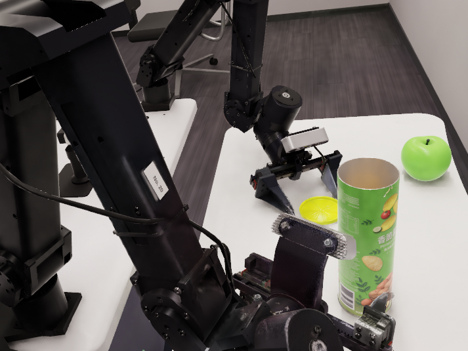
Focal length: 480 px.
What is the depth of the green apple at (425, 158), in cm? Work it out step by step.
Real size ≈ 7.9 cm
Endpoints: (425, 135), (425, 180)
Apparent size = 180 - 135 = 45 px
Depth = focal length · real size / apparent size = 480 · 7.9 / 45 = 84.3 cm
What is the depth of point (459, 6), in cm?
197.1
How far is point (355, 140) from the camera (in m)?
1.00
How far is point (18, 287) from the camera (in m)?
0.50
